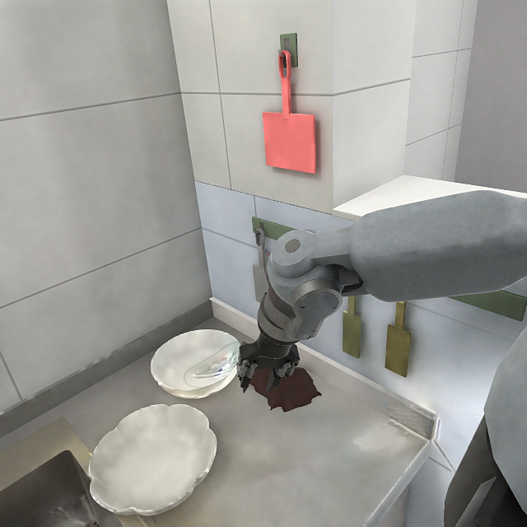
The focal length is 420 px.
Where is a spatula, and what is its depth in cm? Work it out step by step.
Pixel: (299, 143)
Edges: (287, 51), (290, 169)
Apparent size = sqrt((290 - 287)**2 + (169 - 51)**2) = 118 px
Physical size ~ 17.7 cm
Distance = focal length * physical size / apparent size = 420 * 17.7 / 118 = 63.0 cm
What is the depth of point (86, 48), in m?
0.719
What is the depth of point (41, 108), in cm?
69.7
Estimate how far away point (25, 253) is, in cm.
74.2
